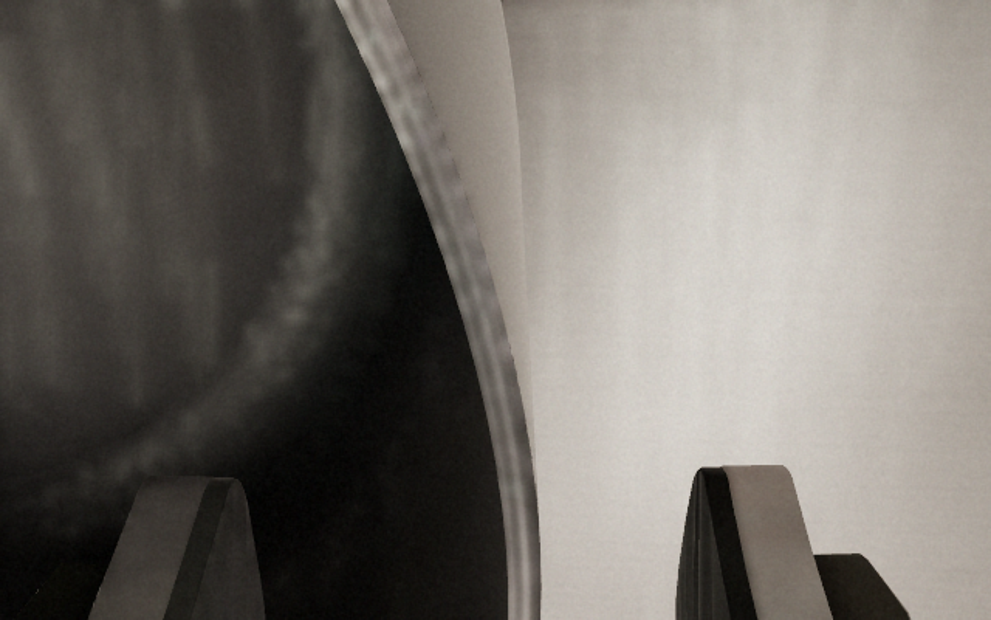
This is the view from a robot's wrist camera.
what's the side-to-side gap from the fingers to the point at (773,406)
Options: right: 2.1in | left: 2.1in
right: 2.1in
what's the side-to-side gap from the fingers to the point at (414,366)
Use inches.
Left: 0.4in
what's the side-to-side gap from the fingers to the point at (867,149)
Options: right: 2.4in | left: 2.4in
right: 2.4in
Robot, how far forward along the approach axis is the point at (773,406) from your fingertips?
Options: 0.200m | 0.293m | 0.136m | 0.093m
0.093m
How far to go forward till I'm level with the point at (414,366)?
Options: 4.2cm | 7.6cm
7.6cm
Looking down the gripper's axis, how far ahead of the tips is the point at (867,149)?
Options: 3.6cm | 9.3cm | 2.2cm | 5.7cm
9.3cm
